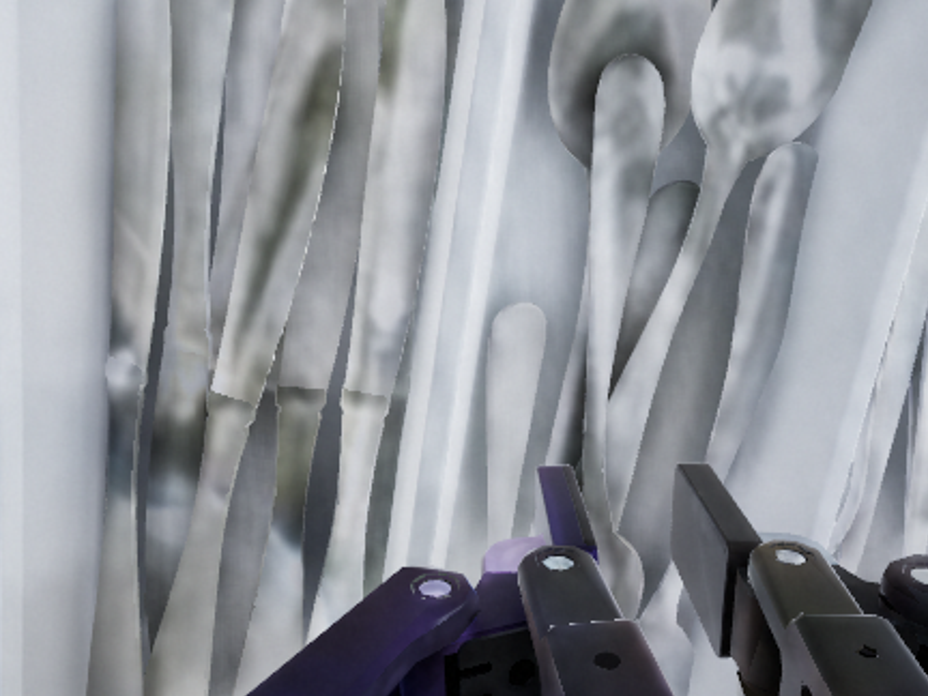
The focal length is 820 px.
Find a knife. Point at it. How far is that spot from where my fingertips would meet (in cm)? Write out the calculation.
Where the fingertips would meet: at (620, 508), depth ≈ 17.0 cm
Knife: at (374, 323), depth ≈ 20.5 cm
Ahead = object depth - fingertip depth = 20.5 - 17.0 = 3.5 cm
Right of the fingertips ≈ -5.7 cm
Down from the fingertips ≈ -4.1 cm
Straight-line distance = √(ahead² + right² + down²) = √(3.5² + (-5.7)² + (-4.1)²) = 7.8 cm
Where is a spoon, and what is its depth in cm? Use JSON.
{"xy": [630, 76], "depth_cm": 19.0}
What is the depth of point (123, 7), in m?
0.183
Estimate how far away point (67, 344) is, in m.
0.190
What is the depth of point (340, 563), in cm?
21.9
